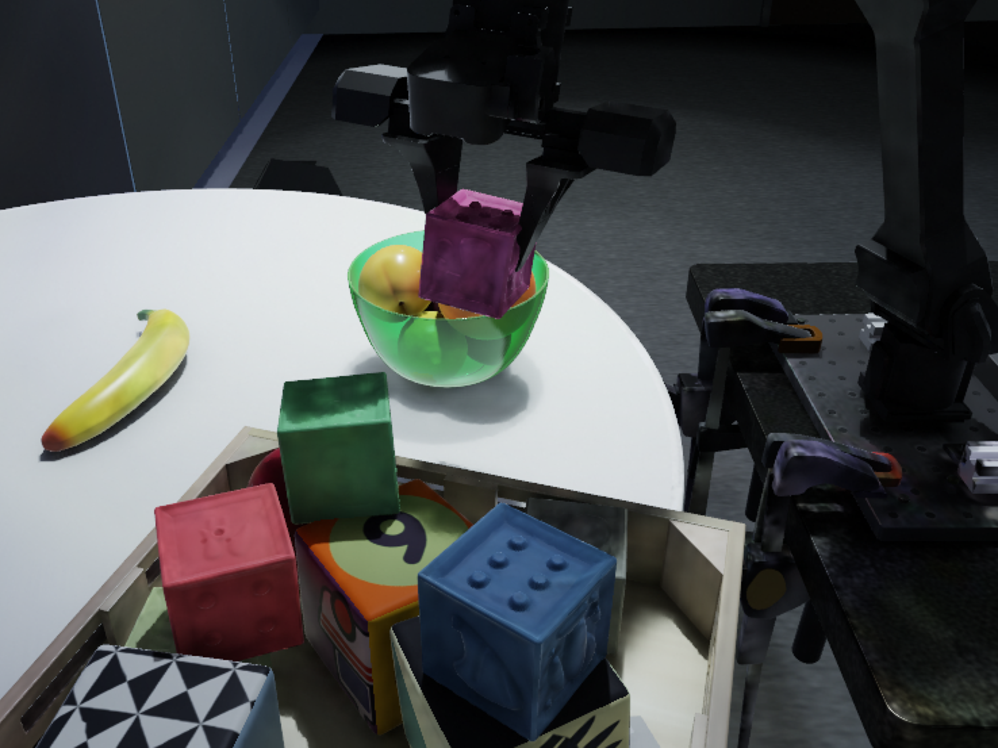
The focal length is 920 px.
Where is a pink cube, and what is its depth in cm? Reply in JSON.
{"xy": [476, 245], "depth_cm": 52.0}
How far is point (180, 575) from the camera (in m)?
0.381
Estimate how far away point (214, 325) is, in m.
0.796
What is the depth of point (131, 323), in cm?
80.3
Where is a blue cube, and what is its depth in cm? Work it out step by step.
Position in the image: (526, 601)
Edge pixels: (459, 695), (564, 532)
Apparent span = sqrt((564 - 459)^2 + (695 - 532)^2) = 194 px
Real span: about 7.5 cm
Depth = focal length * real span / apparent span = 920 * 7.5 / 194 = 35.6 cm
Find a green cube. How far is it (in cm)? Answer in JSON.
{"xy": [314, 429], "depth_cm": 43.2}
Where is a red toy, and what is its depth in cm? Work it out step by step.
Position in the image: (258, 610)
Edge pixels: (212, 495), (246, 658)
Apparent span = sqrt((246 - 212)^2 + (658 - 495)^2) = 167 px
Real span: about 7.4 cm
Depth = focal length * real span / apparent span = 920 * 7.4 / 167 = 40.8 cm
